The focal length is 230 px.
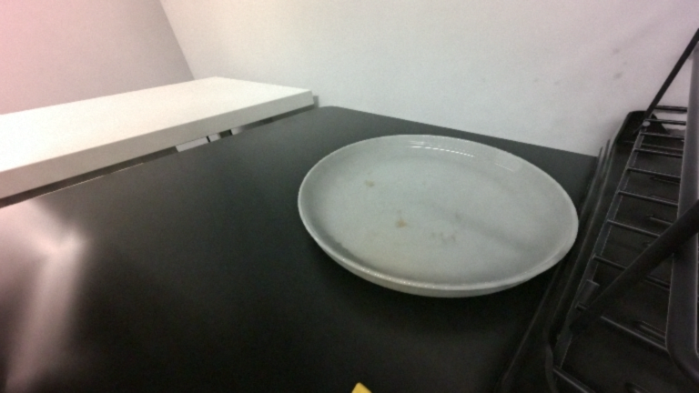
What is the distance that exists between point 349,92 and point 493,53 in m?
0.259

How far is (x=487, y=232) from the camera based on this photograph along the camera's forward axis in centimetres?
14.9

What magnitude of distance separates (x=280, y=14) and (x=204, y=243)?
545 millimetres

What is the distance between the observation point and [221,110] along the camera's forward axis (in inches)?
17.05

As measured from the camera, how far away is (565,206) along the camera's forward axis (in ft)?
0.461

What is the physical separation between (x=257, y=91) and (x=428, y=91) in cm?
42.8

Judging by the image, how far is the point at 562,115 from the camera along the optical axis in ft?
0.806

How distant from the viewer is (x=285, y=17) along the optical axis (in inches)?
19.48

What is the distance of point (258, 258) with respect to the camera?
0.157 meters

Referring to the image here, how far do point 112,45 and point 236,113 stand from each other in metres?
1.205

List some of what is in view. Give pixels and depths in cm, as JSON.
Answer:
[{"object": "black dish rack", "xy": [681, 344], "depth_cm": 3.8}, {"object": "white plate", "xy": [441, 191], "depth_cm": 19.0}]

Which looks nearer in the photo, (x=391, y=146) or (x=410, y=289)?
(x=410, y=289)

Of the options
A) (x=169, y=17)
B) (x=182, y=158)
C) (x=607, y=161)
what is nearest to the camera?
(x=607, y=161)

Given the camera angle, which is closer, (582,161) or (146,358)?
(146,358)

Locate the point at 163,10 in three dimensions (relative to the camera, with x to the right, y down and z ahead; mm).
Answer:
(-911, -911, 1120)

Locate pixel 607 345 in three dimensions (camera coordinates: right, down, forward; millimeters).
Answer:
(100, 57, 88)

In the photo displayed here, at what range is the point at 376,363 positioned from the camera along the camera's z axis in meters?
0.101

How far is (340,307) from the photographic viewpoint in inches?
4.87
